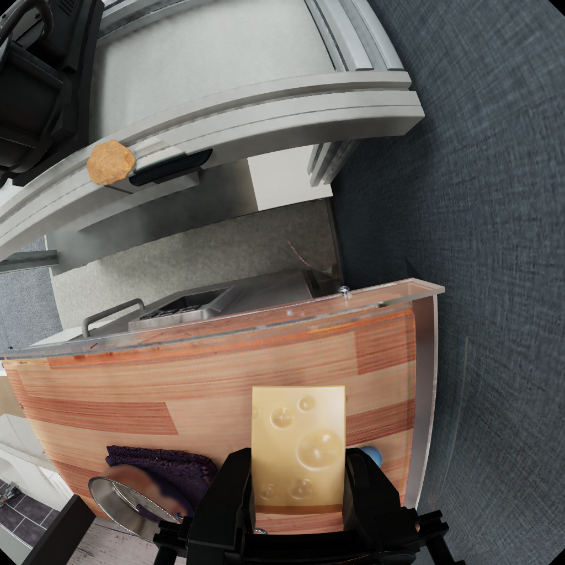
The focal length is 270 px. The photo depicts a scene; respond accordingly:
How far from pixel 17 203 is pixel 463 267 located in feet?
1.28

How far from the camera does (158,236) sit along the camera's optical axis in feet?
1.70

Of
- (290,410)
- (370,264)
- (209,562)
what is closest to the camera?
(209,562)

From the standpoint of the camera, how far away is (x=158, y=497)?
139 mm

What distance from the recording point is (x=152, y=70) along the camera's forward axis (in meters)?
0.17

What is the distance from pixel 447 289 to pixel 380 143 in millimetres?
189

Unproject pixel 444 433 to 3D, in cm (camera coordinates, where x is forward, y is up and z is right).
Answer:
(22.4, -16.7, 17.9)

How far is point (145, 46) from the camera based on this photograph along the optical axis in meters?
0.17

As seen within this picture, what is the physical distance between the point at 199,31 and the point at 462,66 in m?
0.23

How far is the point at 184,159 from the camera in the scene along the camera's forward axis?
0.495 ft

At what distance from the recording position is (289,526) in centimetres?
18.6

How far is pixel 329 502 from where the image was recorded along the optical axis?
0.08 m

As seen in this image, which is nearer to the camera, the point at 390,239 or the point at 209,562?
the point at 209,562

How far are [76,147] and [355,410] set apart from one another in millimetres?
279

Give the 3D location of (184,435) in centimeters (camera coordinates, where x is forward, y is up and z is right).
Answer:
(17.0, -11.6, -7.4)

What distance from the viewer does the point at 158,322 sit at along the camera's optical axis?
28.2 centimetres

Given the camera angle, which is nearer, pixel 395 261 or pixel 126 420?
pixel 126 420

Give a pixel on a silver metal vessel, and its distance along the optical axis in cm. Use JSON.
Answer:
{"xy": [121, 483], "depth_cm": 13.2}
